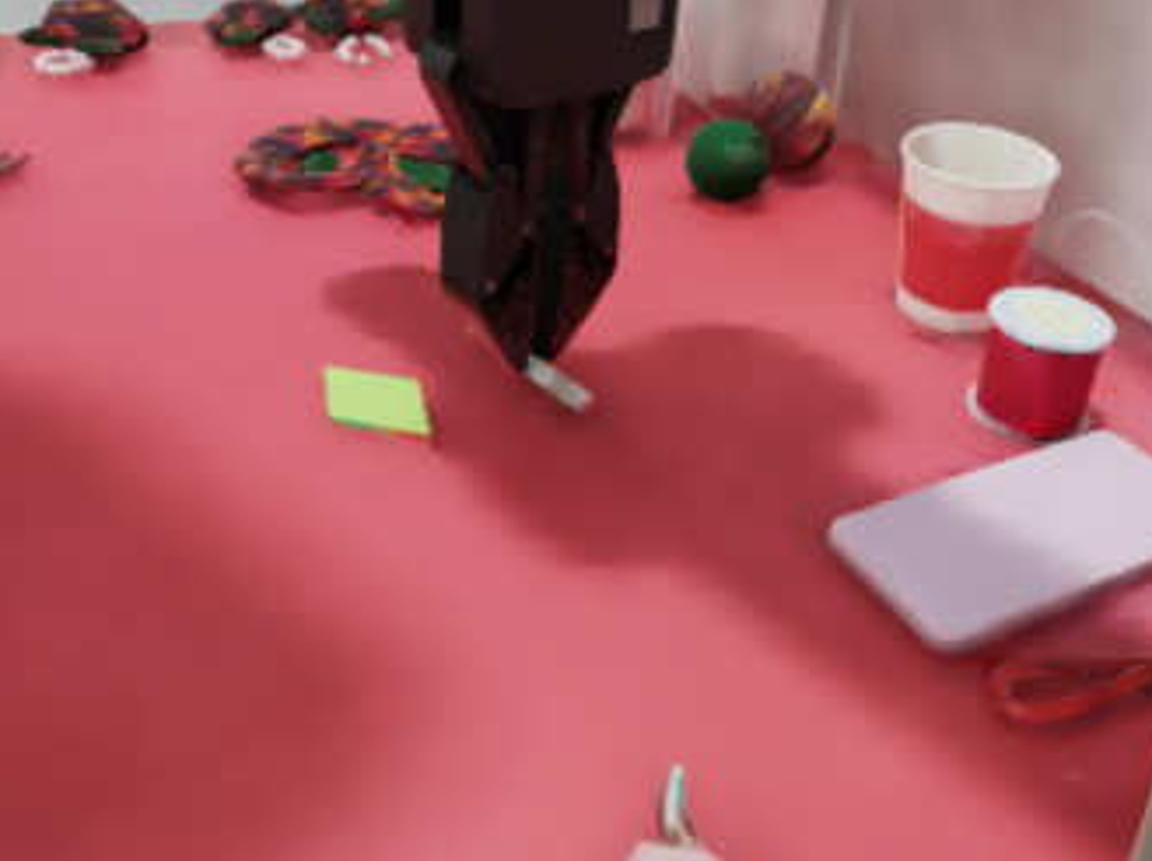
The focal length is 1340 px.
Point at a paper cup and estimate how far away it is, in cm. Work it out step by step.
Pixel: (982, 215)
Edge pixels: (972, 335), (983, 126)
Apparent span = sqrt((983 - 972)^2 + (335 - 126)^2) = 209 px
Actual span ≈ 10.0 cm
Distance from the camera = focal length * actual span / apparent span = 1340 * 10.0 / 209 = 64.1 cm
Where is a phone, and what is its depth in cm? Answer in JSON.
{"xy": [1111, 523], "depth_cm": 49.4}
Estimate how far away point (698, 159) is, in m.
0.704
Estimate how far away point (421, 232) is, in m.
0.653
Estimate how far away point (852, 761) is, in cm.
39.5
